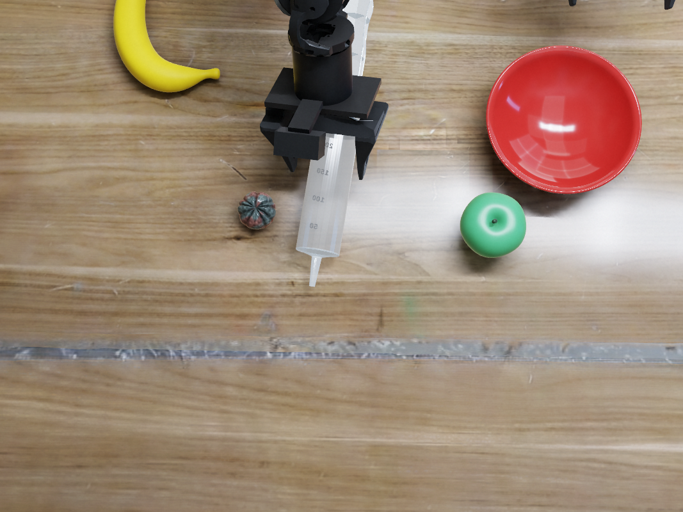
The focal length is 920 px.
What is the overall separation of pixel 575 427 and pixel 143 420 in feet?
1.491

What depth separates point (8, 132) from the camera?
3.382 feet

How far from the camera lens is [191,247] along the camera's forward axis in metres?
1.002

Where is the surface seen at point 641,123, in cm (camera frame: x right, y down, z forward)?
(31.5, -13.9, 96.1)

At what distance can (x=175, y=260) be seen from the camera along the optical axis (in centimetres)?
100.0

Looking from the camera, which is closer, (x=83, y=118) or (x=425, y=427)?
(x=425, y=427)

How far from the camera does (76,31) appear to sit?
3.454 ft

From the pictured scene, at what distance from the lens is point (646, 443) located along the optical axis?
3.129 feet

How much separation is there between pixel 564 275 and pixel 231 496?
424 mm

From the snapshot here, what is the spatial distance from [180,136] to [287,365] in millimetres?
283

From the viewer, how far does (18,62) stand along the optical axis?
104.7 cm

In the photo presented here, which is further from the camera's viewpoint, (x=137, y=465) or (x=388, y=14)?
(x=388, y=14)

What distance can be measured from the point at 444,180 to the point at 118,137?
0.367 m

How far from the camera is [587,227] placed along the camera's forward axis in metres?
0.999

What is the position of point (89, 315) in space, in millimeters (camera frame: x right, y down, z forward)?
(-271, 64, 990)

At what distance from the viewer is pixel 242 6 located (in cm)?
105.5
